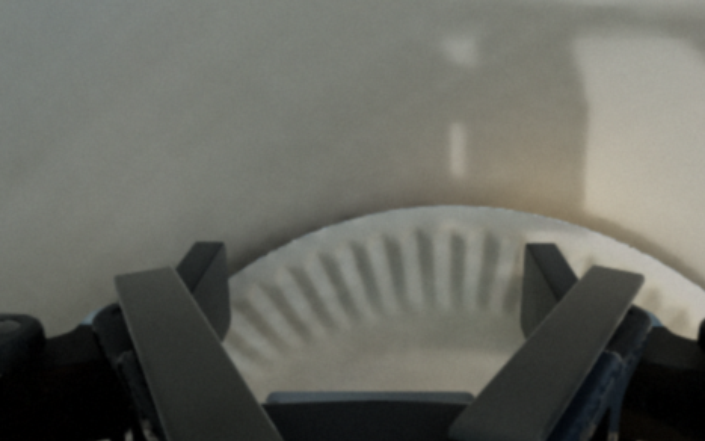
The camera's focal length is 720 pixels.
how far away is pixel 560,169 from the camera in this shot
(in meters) 0.190 m
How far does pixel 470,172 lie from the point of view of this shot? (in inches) 7.6 in
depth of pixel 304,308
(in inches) 7.9 in
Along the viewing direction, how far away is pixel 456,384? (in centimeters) 20.8 cm
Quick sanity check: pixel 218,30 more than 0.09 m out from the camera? yes
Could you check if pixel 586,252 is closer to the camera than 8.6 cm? no
